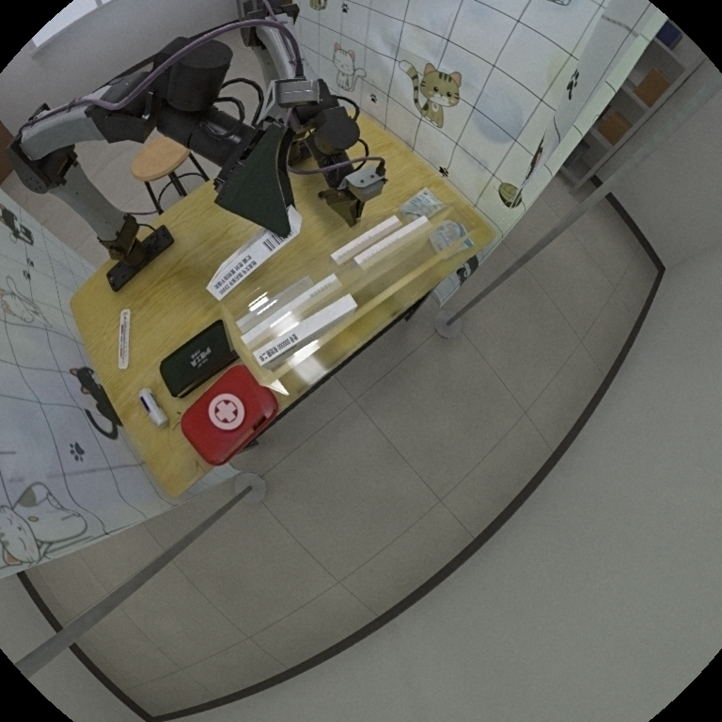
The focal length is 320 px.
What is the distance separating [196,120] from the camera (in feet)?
0.76

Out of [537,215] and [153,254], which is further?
[537,215]

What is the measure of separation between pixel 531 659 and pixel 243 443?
976 mm

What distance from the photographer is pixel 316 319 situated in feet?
1.00

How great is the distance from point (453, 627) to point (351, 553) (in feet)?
1.83

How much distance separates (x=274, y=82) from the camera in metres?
0.21

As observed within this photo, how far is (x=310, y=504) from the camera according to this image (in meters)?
1.25

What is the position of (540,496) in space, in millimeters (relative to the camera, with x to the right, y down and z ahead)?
(819, 621, 1204)

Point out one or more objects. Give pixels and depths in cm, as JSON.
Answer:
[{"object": "black zip pouch", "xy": [192, 359], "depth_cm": 56.9}, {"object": "stool", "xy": [154, 154], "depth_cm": 98.3}, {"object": "white thermometer", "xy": [123, 329], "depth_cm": 58.6}, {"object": "white small bottle", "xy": [155, 415], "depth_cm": 54.1}]

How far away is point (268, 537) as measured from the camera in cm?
120.8

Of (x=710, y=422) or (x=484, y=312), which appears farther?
(x=484, y=312)

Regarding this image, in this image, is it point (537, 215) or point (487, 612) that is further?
point (537, 215)

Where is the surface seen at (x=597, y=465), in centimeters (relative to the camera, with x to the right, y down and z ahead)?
(100.8, 44.7, 104.3)

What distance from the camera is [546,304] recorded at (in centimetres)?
154.8

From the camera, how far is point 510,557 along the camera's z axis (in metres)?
1.01

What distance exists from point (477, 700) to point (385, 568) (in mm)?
779

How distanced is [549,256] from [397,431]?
1.38 meters

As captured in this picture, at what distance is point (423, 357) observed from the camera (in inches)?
55.86
